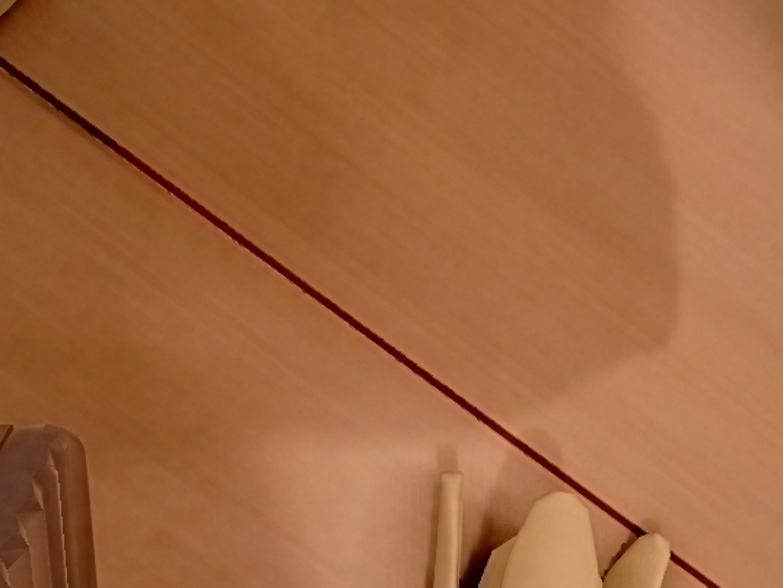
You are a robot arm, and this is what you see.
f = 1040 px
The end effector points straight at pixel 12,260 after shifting three inches left and zero inches up.
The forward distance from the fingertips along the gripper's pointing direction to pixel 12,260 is four inches.
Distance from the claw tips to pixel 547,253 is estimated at four inches.
